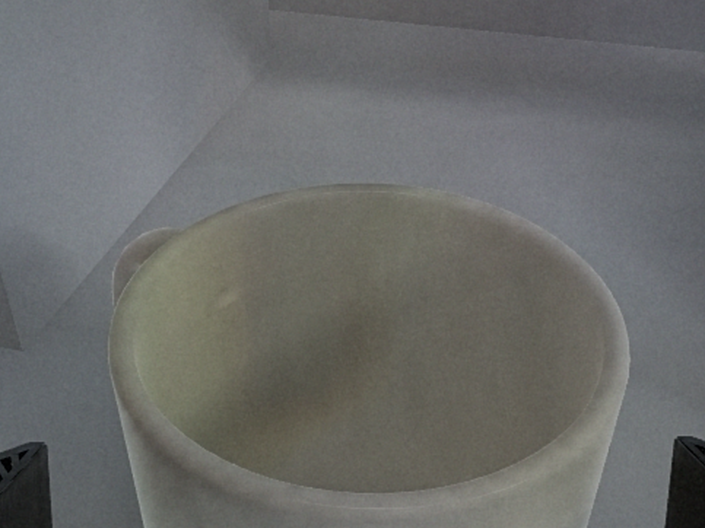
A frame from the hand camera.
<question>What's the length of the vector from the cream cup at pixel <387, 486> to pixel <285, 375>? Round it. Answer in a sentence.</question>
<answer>The real-world distance between the cream cup at pixel <387, 486> and pixel <285, 375> is approximately 5 centimetres.</answer>
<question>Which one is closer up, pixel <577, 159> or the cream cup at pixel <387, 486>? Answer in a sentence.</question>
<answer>Checking pixel <577, 159> against the cream cup at pixel <387, 486>, the one with less depth is the cream cup at pixel <387, 486>.</answer>
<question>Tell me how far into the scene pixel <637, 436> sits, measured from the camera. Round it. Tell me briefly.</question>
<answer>The camera sees pixel <637, 436> at a depth of 25 centimetres.</answer>
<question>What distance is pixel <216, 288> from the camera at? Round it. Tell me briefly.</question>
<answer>Pixel <216, 288> sits 17 centimetres from the camera.</answer>
